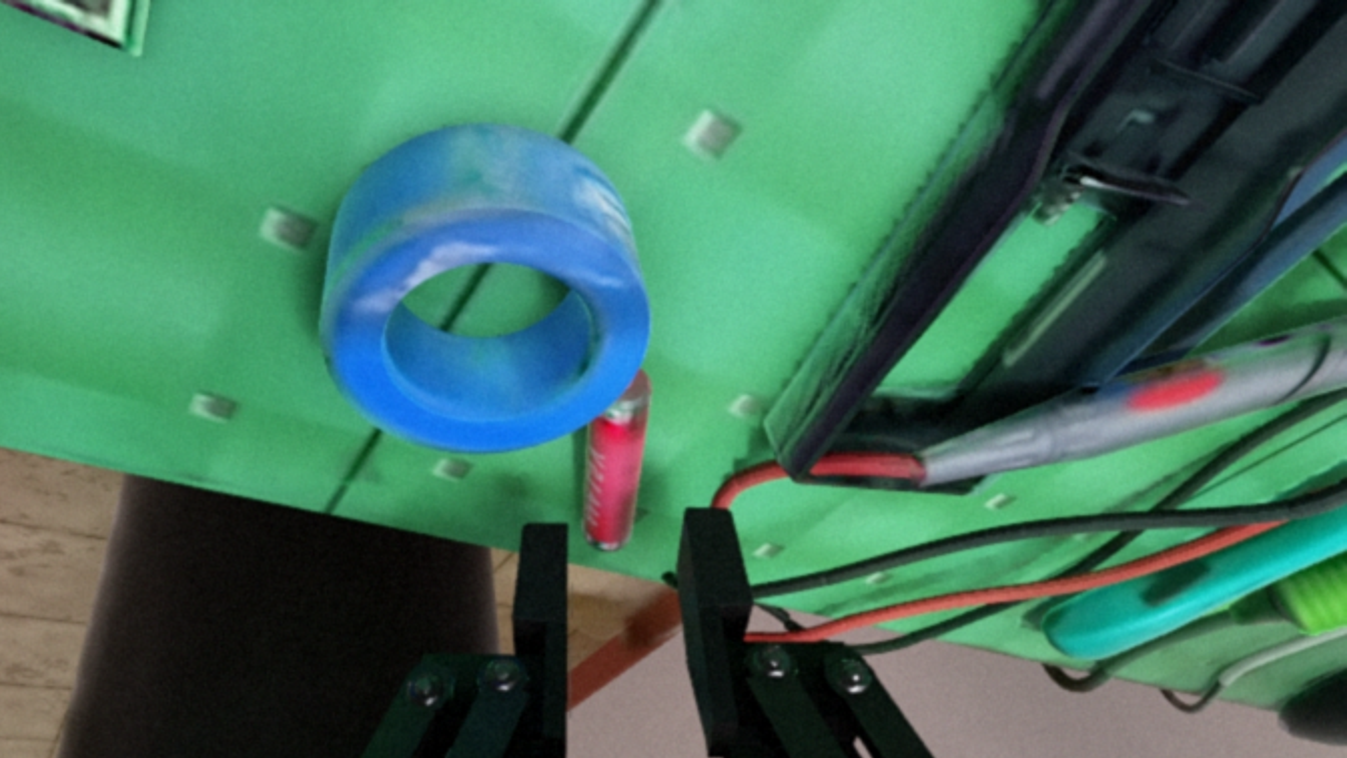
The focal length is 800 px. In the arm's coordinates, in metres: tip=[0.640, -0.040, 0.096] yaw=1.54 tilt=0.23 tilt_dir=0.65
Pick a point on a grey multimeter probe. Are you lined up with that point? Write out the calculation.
Grey multimeter probe: at (1087, 438)
Spot straight below the gripper: (612, 490)
Offset right in the image ~ 0.074 m
Offset up in the image ~ 0.013 m
Image right, in the arm's axes = (cos(yaw), sin(yaw)) = (cos(1.54), sin(1.54)) = (0.031, 1.000)
Image up, in the arm's axes = (-sin(yaw), cos(yaw)) = (-1.000, 0.031)
Move = offset right * image right + offset up * image up = 0.074 * (0.031, 1.000) + 0.013 * (-1.000, 0.031) = (-0.011, 0.074) m
Goal = tip + move = (0.640, -0.040) + (-0.011, 0.074) = (0.629, 0.034) m
Length of the move = sqrt((-0.011)**2 + 0.074**2) = 0.075 m
Lined up (within 0.02 m)? 0.075 >= 0.02, so no
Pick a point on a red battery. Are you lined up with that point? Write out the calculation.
Red battery: at (608, 438)
Spot straight below the gripper: (612, 490)
Offset right in the image ~ -0.001 m
Offset up in the image ~ 0.013 m
Image right, in the arm's axes = (cos(yaw), sin(yaw)) = (cos(1.54), sin(1.54)) = (0.031, 1.000)
Image up, in the arm's axes = (-sin(yaw), cos(yaw)) = (-1.000, 0.031)
Move = offset right * image right + offset up * image up = -0.001 * (0.031, 1.000) + 0.013 * (-1.000, 0.031) = (-0.013, -0.001) m
Goal = tip + move = (0.640, -0.040) + (-0.013, -0.001) = (0.627, -0.041) m
Length of the move = sqrt((-0.013)**2 + (-0.001)**2) = 0.013 m
Lined up (within 0.02 m)? 0.013 < 0.02, so yes
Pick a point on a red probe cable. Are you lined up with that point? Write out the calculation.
Red probe cable: at (965, 598)
Spot straight below the gripper: (612, 490)
Offset right in the image ~ 0.091 m
Offset up in the image ~ -0.066 m
Image right, in the arm's axes = (cos(yaw), sin(yaw)) = (cos(1.54), sin(1.54)) = (0.031, 1.000)
Image up, in the arm's axes = (-sin(yaw), cos(yaw)) = (-1.000, 0.031)
Move = offset right * image right + offset up * image up = 0.091 * (0.031, 1.000) + (-0.066) * (-1.000, 0.031) = (0.069, 0.089) m
Goal = tip + move = (0.640, -0.040) + (0.069, 0.089) = (0.709, 0.049) m
Length of the move = sqrt(0.069**2 + 0.089**2) = 0.113 m
Lined up (within 0.02 m)? 0.113 >= 0.02, so no
